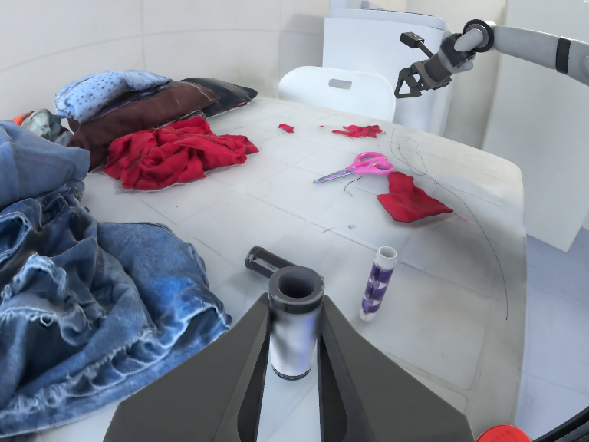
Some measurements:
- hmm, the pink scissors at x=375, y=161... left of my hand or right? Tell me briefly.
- Looks like right.
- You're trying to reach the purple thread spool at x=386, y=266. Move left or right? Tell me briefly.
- Easy: right.
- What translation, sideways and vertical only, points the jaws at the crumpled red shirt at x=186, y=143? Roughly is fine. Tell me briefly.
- That's 0.15 m left and 0.01 m up.
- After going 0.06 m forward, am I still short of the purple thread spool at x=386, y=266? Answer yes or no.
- no
